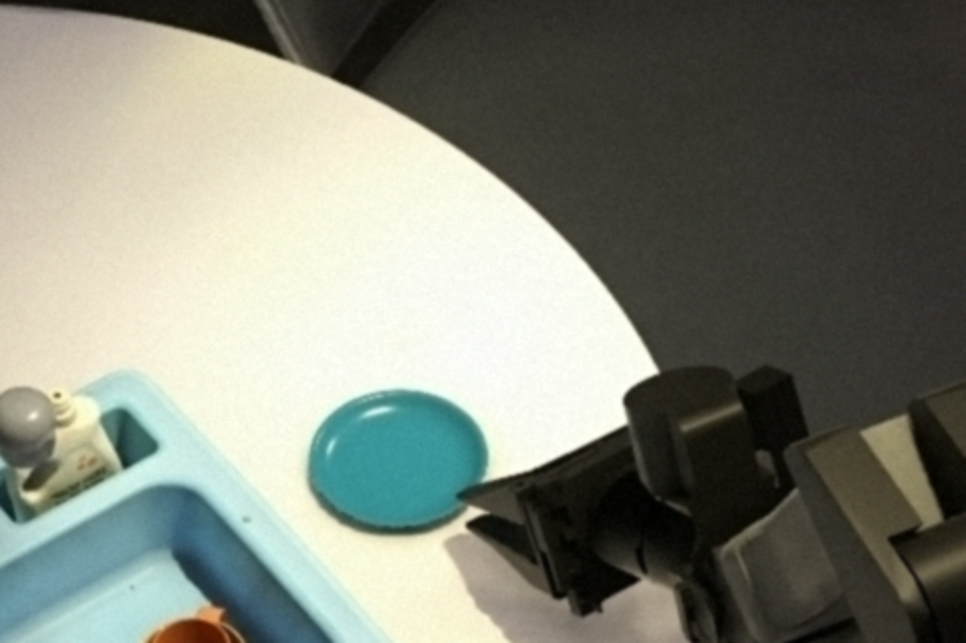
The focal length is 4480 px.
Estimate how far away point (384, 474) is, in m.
2.51
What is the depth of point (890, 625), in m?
1.98
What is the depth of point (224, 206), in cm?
265.0
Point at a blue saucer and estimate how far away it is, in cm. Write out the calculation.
Position in the image: (374, 442)
Edge pixels: (308, 458), (488, 458)
Size in pixels = 488 − 308 = 180 px
Actual size ≈ 10.0 cm
Depth = focal length × actual size ÷ size in pixels = 4480 × 10.0 ÷ 180 = 248.9 cm
